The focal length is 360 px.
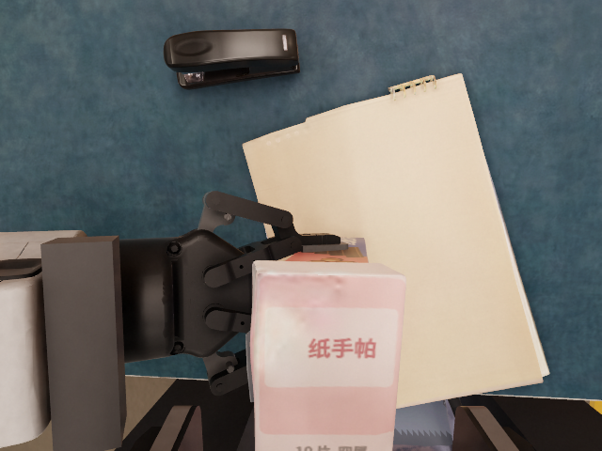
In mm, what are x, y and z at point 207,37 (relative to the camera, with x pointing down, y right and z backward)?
(-159, -79, -305)

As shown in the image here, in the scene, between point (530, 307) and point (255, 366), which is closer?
point (255, 366)

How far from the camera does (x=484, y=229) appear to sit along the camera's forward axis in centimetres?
34.1

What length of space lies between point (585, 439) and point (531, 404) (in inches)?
3.19

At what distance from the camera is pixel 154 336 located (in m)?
0.199

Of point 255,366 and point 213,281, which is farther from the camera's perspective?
point 213,281

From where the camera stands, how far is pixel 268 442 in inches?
5.28

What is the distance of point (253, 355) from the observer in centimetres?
12.7

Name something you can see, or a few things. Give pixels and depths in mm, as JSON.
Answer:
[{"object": "black stapler", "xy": [216, 48], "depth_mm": 306}]

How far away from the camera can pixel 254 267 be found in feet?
0.442

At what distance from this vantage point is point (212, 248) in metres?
0.231

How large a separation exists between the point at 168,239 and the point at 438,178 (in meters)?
0.247

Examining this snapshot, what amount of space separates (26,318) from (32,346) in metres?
0.011

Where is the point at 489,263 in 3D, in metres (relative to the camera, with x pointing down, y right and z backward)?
(0.036, 0.178, -0.342)

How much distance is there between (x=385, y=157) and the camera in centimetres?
34.4

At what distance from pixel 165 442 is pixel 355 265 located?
0.082m

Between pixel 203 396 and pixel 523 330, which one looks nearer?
pixel 523 330

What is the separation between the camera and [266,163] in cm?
35.4
